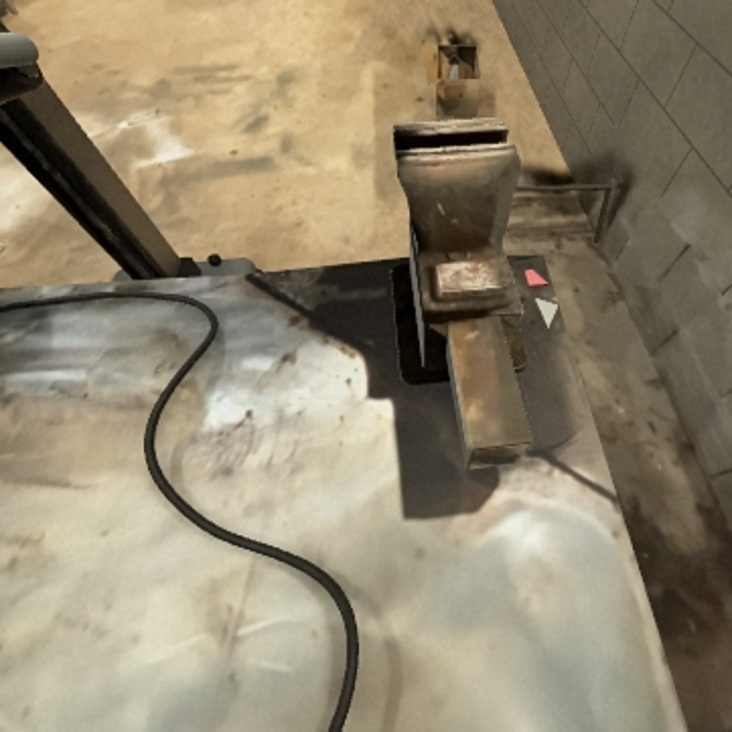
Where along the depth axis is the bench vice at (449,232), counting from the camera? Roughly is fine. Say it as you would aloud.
Thirty centimetres.

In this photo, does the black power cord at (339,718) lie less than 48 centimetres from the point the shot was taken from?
Yes.

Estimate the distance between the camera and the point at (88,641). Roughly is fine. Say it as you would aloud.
Thirty-five centimetres.

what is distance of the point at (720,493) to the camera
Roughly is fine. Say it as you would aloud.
One hundred eleven centimetres.

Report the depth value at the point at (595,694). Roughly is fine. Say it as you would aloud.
Twenty-nine centimetres.

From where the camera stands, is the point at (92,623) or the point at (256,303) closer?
The point at (92,623).

